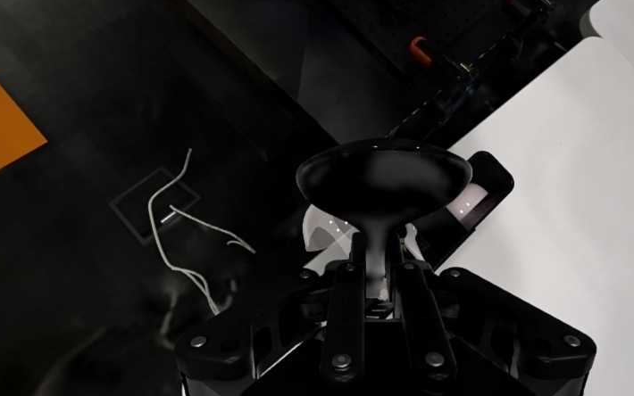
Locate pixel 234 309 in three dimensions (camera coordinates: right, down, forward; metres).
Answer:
(-0.028, 0.039, 0.129)

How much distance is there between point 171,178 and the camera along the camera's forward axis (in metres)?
1.26

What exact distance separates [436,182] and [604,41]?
2.507 ft

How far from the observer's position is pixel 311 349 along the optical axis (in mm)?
110

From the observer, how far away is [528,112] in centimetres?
56.7

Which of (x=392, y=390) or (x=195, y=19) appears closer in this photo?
(x=392, y=390)

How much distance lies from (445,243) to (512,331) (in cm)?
32.8

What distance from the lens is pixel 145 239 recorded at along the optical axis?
1195mm

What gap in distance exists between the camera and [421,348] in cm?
9.7

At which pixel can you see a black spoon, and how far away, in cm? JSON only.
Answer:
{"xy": [418, 173], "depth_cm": 13.1}

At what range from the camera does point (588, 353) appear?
0.309ft

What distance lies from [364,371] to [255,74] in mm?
485

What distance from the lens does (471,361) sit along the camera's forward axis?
99mm

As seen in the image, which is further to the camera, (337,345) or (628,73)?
(628,73)

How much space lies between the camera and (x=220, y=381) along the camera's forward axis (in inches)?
4.34

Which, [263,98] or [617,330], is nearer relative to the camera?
[617,330]

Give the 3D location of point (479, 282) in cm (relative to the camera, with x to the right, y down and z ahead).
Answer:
(6.4, 3.3, 13.2)

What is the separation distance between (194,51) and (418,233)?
1067mm
